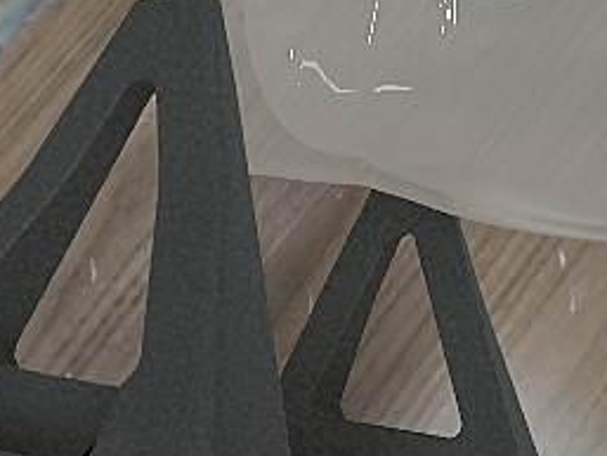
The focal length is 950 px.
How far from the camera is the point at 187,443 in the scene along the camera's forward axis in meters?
0.101

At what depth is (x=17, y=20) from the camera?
1.323ft

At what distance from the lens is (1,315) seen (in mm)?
137

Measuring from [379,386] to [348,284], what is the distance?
149mm

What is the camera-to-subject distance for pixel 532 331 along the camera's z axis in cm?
37.2

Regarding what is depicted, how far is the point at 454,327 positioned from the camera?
0.212 metres

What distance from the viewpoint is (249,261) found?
122 mm

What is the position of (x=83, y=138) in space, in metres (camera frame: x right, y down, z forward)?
(-0.032, -0.013, 0.138)

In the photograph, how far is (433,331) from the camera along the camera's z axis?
37.1cm

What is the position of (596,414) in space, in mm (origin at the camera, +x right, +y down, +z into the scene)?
(106, 69, 364)

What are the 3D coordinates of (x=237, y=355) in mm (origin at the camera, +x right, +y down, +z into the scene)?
(-8, 15, 112)

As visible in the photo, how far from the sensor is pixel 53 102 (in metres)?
0.394

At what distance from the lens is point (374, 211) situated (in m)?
0.226
